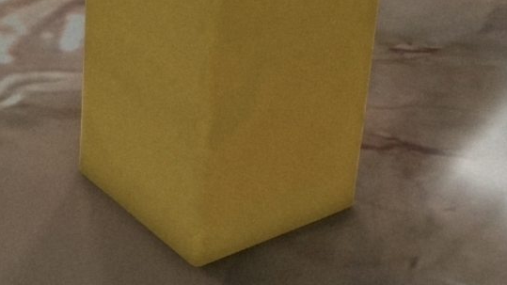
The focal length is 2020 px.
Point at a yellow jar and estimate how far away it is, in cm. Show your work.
Location: (270, 0)
Endpoints: (83, 38), (372, 53)
Apparent size = √((372 − 83)² + (53 − 38)²) = 289 px
Actual size ≈ 7.5 cm
Depth = focal length × actual size / apparent size = 2020 × 7.5 / 289 = 52.4 cm
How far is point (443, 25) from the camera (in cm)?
63.4
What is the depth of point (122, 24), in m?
0.51
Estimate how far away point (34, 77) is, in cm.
59.2
